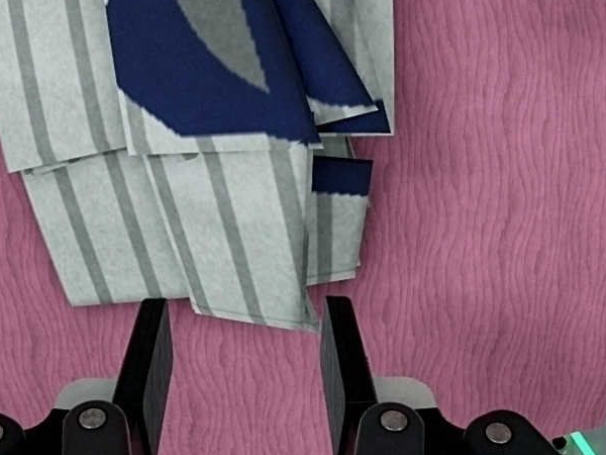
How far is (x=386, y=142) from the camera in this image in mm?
231

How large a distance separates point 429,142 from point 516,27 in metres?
0.069

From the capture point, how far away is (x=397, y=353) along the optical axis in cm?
25.9

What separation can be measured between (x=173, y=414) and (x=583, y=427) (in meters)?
0.244

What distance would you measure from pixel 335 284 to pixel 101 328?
11.6 centimetres

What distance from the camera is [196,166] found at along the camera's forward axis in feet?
0.596

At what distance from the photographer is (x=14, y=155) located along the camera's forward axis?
198mm

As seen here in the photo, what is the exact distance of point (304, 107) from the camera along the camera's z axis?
15.4cm

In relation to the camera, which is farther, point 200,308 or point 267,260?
point 200,308

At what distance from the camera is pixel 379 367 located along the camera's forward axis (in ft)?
0.854

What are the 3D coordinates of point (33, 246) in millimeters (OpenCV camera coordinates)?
(-128, 9, 231)

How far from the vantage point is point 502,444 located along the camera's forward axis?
83 mm

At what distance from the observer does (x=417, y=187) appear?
0.238 meters

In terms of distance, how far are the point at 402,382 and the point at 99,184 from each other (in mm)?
154

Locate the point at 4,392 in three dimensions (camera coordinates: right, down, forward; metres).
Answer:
(-0.162, 0.093, 0.251)

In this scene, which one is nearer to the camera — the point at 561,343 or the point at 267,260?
the point at 267,260

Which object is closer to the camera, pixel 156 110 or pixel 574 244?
pixel 156 110
